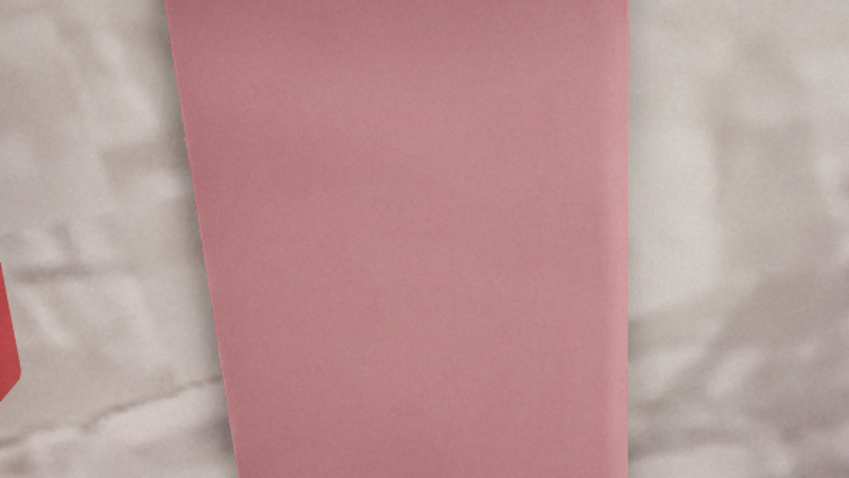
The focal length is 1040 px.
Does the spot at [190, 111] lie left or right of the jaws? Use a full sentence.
Relative to my fingers, the spot at [190, 111] is on my left.
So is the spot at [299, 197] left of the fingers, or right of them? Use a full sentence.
For alignment with the spot at [299, 197], the direction of travel is left.
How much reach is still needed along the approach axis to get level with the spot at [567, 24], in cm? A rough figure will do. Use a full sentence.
The gripper's remaining advance to be level with the spot at [567, 24] is 6 centimeters.
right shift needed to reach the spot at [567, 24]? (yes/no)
yes
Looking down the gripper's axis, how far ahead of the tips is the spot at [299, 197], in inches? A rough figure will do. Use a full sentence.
The spot at [299, 197] lies ahead of the gripper tips, along the gripper axis, by 2 inches.
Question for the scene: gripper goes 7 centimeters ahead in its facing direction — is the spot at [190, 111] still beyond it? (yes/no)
no
